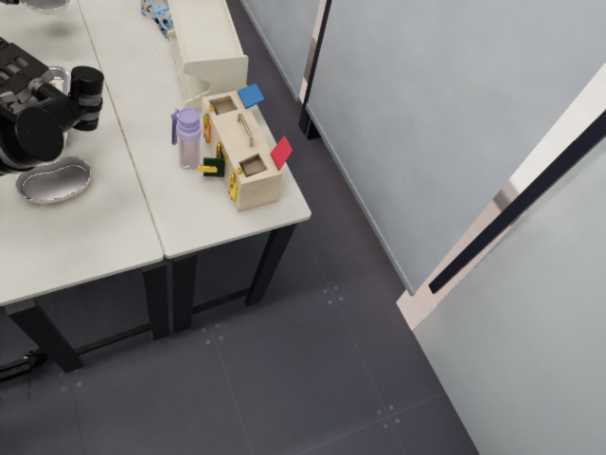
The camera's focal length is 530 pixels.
**Question:** Depth estimate for the kidney dish near (29, 184), please. I need it in centimetres. A rough figure will do. Format: JSON
**Answer:** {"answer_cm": 132}

**Question:** the depth at the spot at (386, 272)? I need it in centimetres. A rough figure will do. Format: JSON
**Answer:** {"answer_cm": 220}

**Question:** the depth at the wooden latch box near (230, 117)? I need it in centimetres. A rough figure will do. Format: JSON
**Answer:** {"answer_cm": 138}

**Question:** Of the clear purple water bottle near (189, 148) and the spot at (258, 346), which lies nearer to the camera? Format: JSON
**Answer:** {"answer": "clear purple water bottle near (189, 148)"}

**Question:** Distance of the spot at (152, 192) from the lens? I need it in centimetres. A rough figure will do. Format: JSON
**Answer:** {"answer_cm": 137}

**Question:** Say the depth of the spot at (115, 413). I need it in centimetres. A rough figure will do. Format: JSON
**Answer:** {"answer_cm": 175}

**Question:** Is the gap between the camera and the spot at (416, 370) smaller than 500 centimetres? Format: JSON
**Answer:** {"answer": true}

